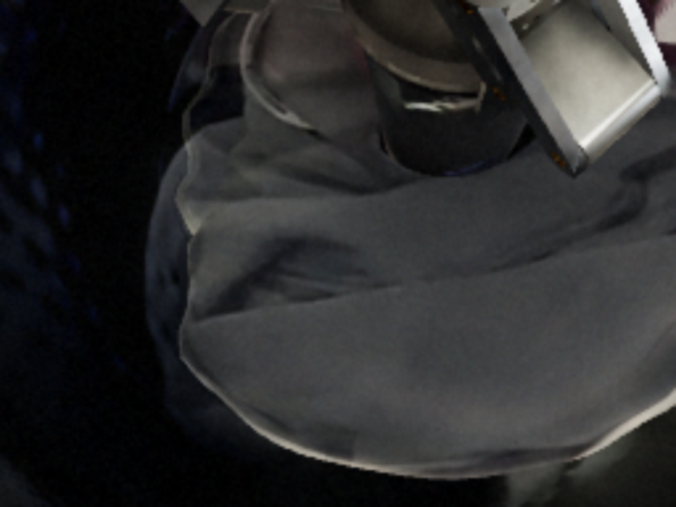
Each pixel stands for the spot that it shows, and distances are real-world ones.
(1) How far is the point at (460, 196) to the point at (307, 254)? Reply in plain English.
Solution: Roughly 84 mm in a straight line.
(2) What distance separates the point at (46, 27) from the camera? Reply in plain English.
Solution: Depth: 327 mm.
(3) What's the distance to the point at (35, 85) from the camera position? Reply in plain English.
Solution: 327 mm.
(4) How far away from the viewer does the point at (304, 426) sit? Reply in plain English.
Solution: About 311 mm.
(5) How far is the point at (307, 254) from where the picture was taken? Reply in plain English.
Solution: Estimated at 314 mm.
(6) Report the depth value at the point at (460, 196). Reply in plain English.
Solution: 326 mm from the camera.
